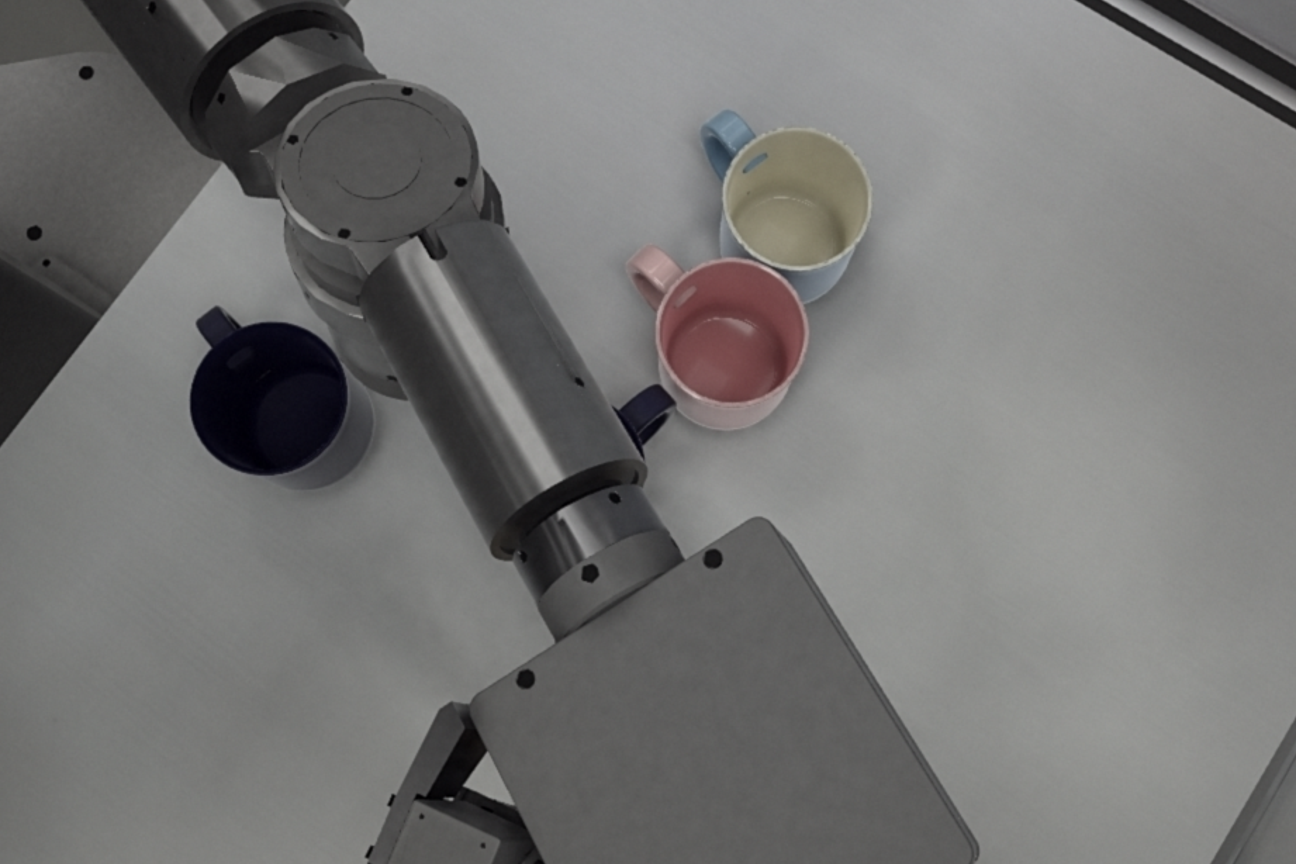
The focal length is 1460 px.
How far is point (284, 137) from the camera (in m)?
0.45
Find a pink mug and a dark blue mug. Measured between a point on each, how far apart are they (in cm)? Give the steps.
Pink mug: at (715, 355), depth ≈ 85.4 cm
Dark blue mug: at (263, 417), depth ≈ 84.0 cm
Difference across the image ≈ 26.2 cm
Depth difference = 85.4 - 84.0 = 1.4 cm
Distance = √(difference across the image² + depth difference²) = √(26.2² + 1.4²) = 26.2 cm
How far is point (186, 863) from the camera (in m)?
0.80
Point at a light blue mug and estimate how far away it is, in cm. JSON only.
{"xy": [777, 211], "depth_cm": 87.1}
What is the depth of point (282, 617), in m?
0.83
